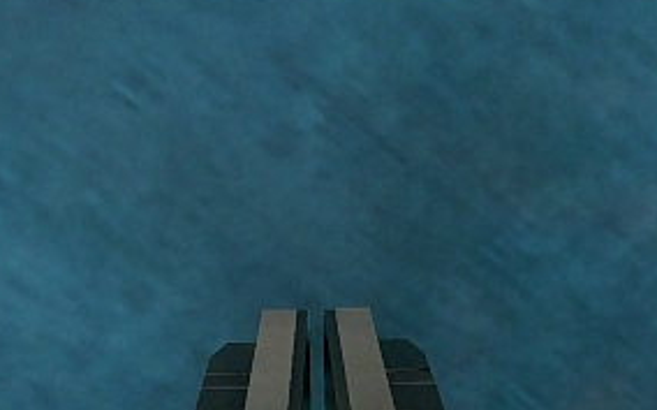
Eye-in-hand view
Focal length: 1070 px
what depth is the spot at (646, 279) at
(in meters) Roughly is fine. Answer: Somewhere near 0.18 m.
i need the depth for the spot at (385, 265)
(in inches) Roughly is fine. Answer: Depth: 7 in.
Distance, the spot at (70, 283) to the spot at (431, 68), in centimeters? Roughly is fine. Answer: Roughly 7 cm in a straight line.
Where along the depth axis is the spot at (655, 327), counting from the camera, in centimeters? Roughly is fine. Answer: About 18 cm.
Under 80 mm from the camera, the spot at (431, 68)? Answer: no
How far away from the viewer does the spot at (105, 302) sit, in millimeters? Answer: It's 177 mm away.
